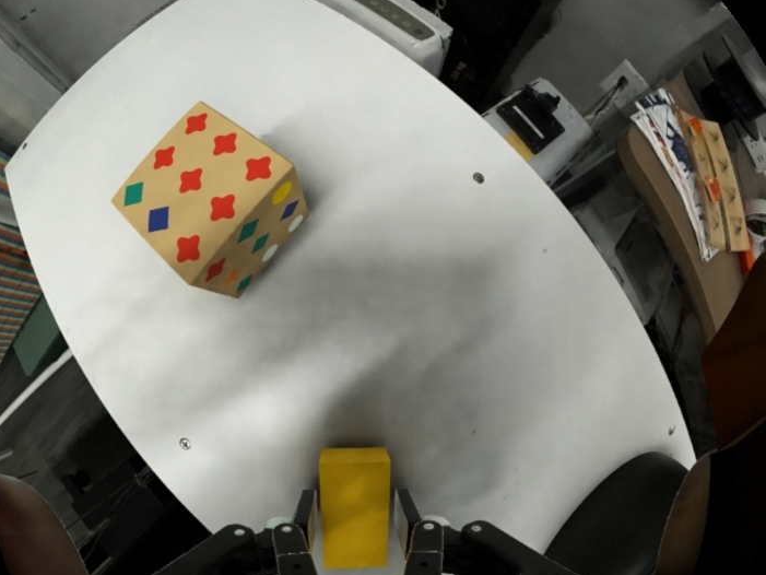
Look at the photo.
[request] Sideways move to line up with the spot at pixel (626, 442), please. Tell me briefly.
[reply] From here, 193 millimeters right.
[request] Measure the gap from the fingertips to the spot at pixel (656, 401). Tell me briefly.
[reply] roughly 228 millimeters
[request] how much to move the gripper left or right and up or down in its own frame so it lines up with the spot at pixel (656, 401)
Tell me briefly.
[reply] Go 225 millimeters right and 33 millimeters up.
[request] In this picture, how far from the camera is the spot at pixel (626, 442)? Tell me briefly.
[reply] I'd say 159 millimeters.
